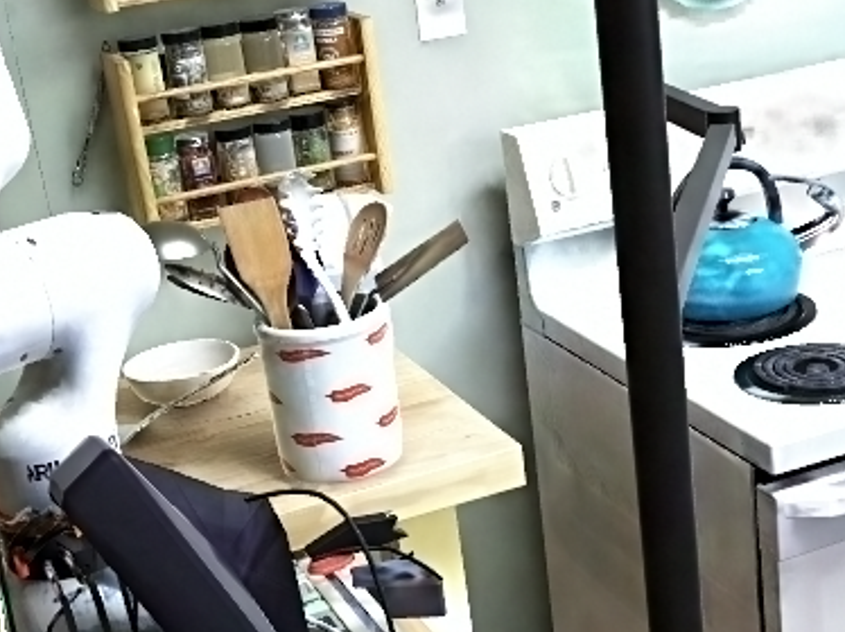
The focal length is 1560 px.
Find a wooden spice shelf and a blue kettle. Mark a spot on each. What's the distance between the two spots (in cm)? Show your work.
Wooden spice shelf: pixel (125, 132), depth ≈ 190.2 cm
Blue kettle: pixel (737, 281), depth ≈ 193.6 cm
Difference in the image plane ≈ 77.4 cm
Depth difference = 193.6 − 190.2 = 3.4 cm
Total distance = √(difference in the image plane² + depth difference²) = √(77.4² + 3.4²) = 77.5 cm
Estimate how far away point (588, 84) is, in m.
2.230
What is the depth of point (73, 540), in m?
1.308
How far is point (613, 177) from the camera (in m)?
0.804
